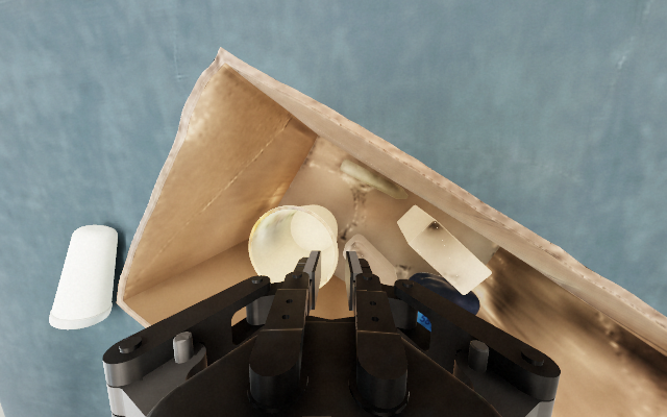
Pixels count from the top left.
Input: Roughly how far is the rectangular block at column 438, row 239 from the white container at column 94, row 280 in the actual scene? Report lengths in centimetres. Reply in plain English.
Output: Roughly 39.0 centimeters in a straight line.
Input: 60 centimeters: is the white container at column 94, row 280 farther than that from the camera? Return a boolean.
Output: false
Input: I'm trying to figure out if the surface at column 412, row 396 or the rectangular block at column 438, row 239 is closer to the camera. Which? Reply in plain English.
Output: The surface at column 412, row 396, I think.
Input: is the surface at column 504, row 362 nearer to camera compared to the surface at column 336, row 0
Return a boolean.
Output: true
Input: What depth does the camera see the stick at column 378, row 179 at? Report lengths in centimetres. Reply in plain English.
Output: The depth is 21.9 centimeters.
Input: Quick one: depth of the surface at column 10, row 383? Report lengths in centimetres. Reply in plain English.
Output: Maybe 38.6 centimeters.
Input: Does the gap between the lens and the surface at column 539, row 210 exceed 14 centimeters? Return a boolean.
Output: true
